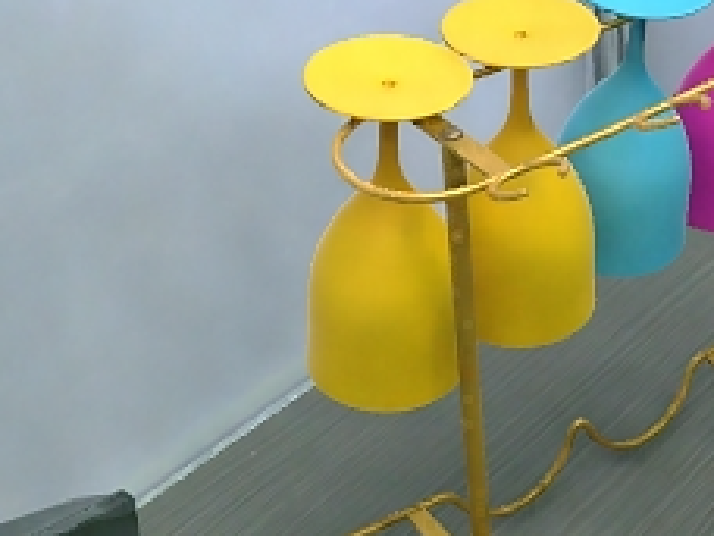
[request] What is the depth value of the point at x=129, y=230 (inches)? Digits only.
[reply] 34.6
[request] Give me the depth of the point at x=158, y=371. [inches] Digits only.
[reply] 36.8
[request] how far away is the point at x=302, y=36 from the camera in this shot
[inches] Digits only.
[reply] 36.5
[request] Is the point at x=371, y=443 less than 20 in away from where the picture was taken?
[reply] No.
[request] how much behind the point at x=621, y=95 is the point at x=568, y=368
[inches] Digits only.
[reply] 10.4
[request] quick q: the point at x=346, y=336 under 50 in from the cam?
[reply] Yes.
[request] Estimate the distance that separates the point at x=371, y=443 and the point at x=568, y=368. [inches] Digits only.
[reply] 6.0
